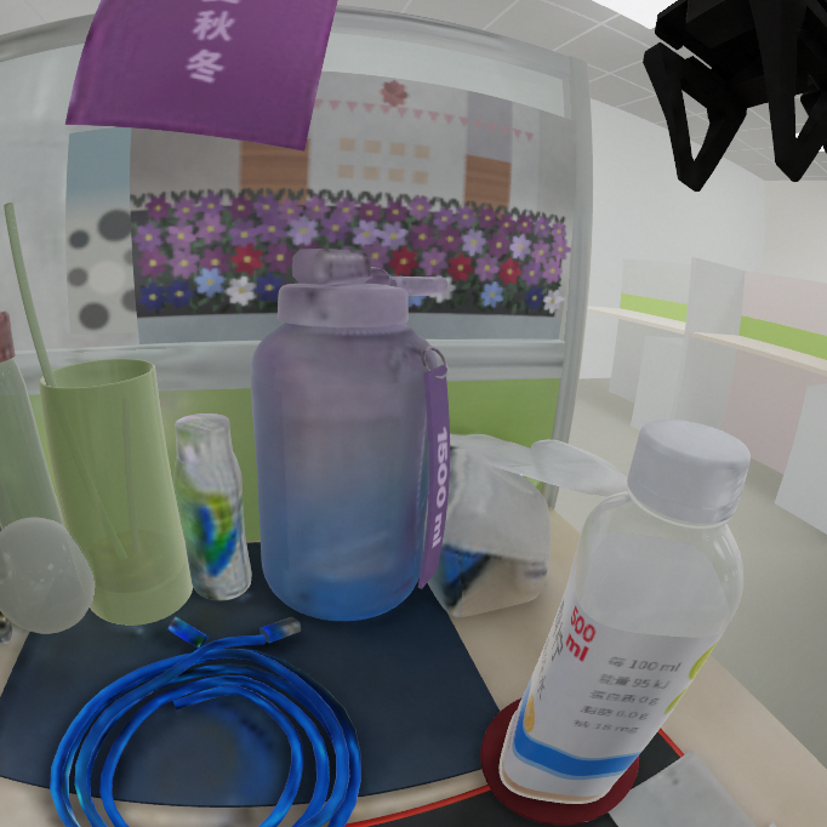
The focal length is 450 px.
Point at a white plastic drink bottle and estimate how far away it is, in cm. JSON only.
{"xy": [648, 589], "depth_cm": 9.9}
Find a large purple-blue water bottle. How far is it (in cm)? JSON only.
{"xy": [369, 393], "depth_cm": 22.3}
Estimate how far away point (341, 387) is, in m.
0.221
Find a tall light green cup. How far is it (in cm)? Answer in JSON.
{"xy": [144, 531], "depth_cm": 23.9}
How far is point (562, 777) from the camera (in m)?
0.122
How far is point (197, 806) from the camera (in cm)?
13.4
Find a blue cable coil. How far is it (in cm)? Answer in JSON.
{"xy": [348, 759], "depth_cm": 16.0}
